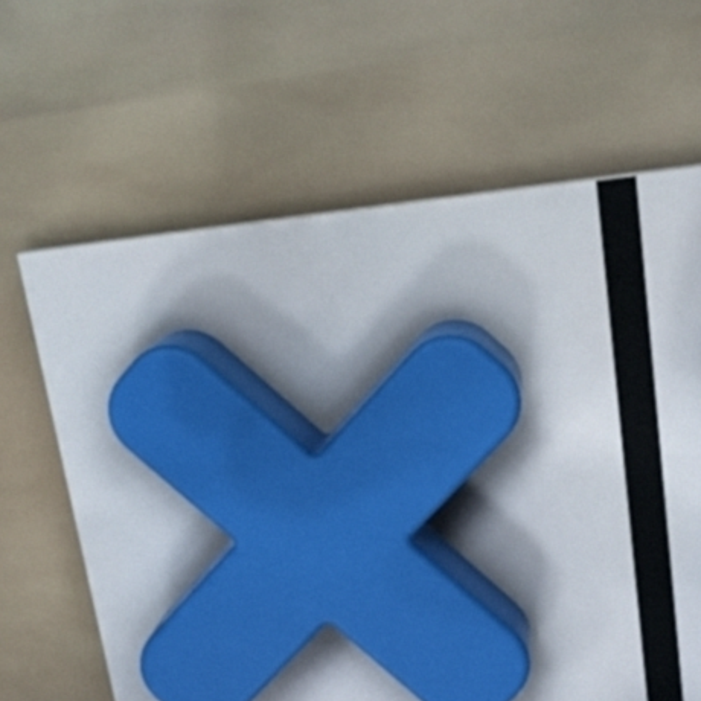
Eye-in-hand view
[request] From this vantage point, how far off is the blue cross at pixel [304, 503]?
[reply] The blue cross at pixel [304, 503] sits about 13.6 cm away.
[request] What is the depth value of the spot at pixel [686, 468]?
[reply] The spot at pixel [686, 468] sits about 13.9 cm away.
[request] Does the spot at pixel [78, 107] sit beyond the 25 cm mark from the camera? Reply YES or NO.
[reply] NO
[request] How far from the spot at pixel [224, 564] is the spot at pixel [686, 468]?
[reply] Around 4.7 cm, point to point.
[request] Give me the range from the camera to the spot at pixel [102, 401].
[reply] 14.6 cm or so.
